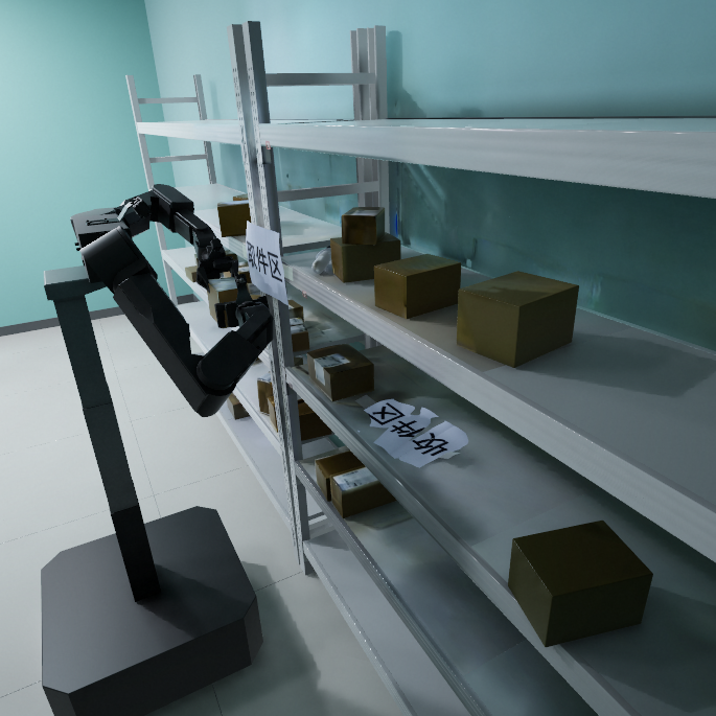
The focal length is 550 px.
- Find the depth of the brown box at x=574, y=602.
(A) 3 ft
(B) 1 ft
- A
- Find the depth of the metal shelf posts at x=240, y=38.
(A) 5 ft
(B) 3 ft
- A
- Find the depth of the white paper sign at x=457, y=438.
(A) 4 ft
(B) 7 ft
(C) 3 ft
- A
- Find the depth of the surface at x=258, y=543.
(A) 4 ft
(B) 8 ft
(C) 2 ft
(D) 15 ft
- B
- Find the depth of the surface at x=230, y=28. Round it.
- 5 ft.
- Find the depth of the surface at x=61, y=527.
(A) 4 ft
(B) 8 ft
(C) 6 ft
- B
